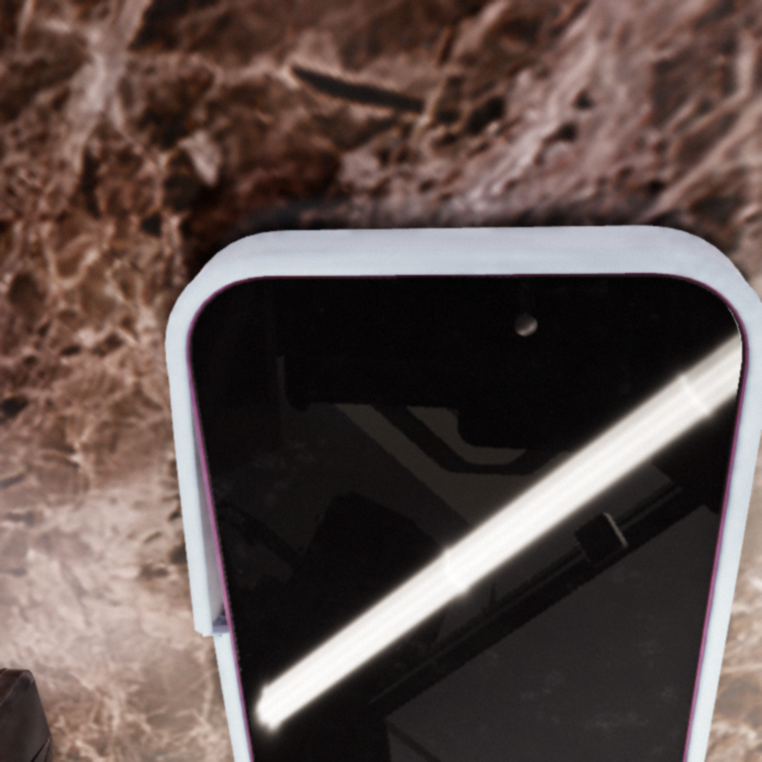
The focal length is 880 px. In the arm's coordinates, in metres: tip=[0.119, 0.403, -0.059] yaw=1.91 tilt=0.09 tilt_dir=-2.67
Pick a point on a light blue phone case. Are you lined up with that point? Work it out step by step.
Light blue phone case: pixel (412, 257)
Where the gripper would land: (436, 562)
Offset right in the picture ≈ -0.004 m
Offset up in the picture ≈ 0.046 m
Picture right, in the arm's axes = (cos(yaw), sin(yaw)) = (cos(1.91), sin(1.91)) = (-0.333, 0.943)
Picture up, in the arm's axes = (-sin(yaw), cos(yaw)) = (-0.943, -0.333)
Move = offset right × picture right + offset up × picture up = -0.004 × (-0.333, 0.943) + 0.046 × (-0.943, -0.333) = (-0.042, -0.019) m
Goal = tip + move = (0.119, 0.403) + (-0.042, -0.019) = (0.077, 0.384) m
Distance to move = √((-0.042)² + (-0.019)²) = 0.046 m
Lined up (within 0.02 m)? 0.046 ≥ 0.02, so no
